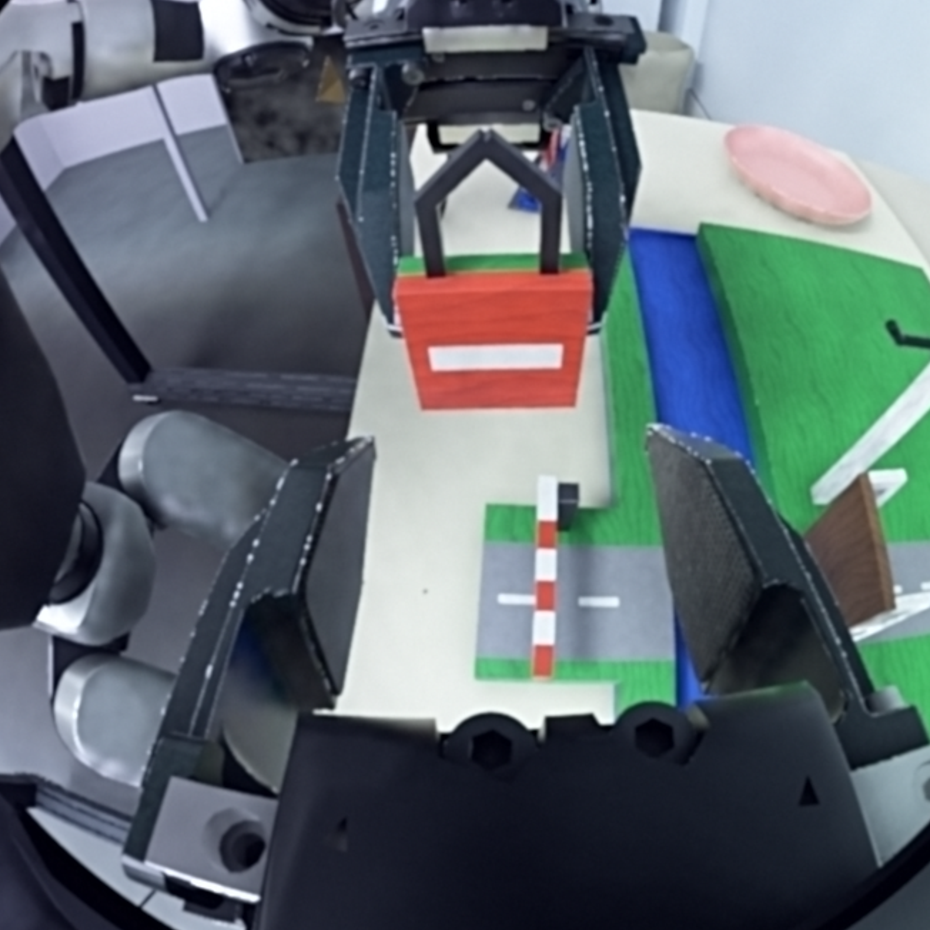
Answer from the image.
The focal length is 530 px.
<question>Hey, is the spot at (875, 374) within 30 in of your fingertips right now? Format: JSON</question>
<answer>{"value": true}</answer>
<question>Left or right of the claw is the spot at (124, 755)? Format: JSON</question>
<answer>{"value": "left"}</answer>
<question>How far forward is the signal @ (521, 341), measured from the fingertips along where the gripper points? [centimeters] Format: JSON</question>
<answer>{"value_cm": 1}</answer>
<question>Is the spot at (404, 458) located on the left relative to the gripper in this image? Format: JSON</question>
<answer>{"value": true}</answer>
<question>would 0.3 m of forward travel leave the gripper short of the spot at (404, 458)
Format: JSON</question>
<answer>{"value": false}</answer>
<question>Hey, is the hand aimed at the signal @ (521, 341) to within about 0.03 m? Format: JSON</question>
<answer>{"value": true}</answer>
